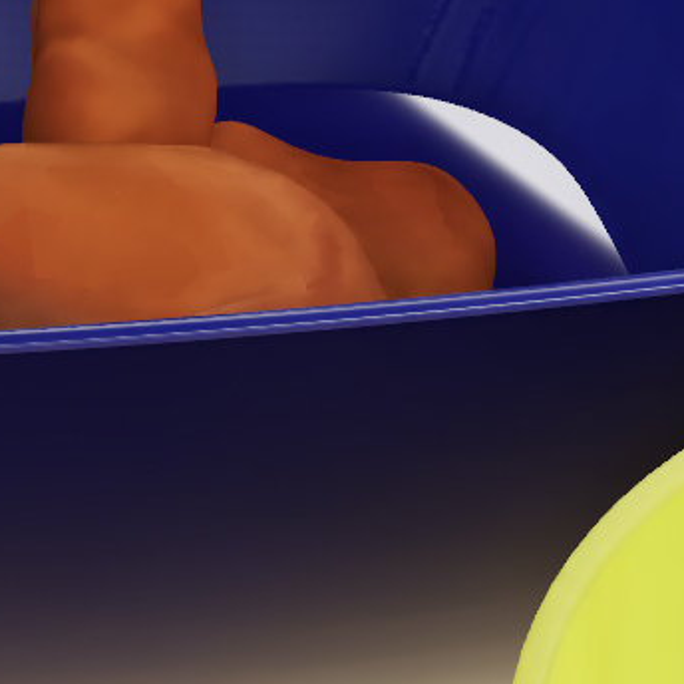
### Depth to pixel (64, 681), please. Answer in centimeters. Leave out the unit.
29.8

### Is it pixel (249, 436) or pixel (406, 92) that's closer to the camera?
pixel (249, 436)

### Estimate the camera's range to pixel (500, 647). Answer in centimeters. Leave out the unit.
30.6

